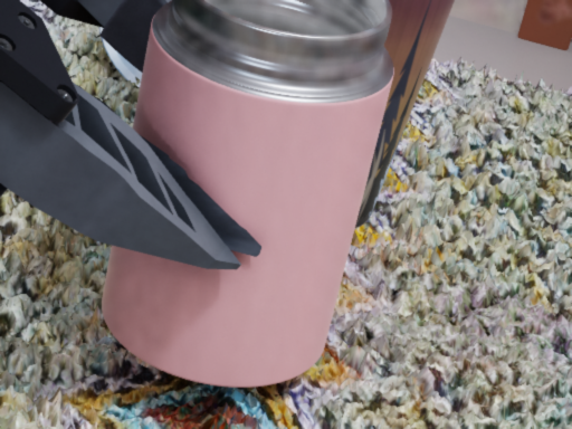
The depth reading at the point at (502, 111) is 734 mm.
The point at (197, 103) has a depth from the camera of 465 mm.
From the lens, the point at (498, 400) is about 551 mm away.
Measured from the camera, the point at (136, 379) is 530 mm away.
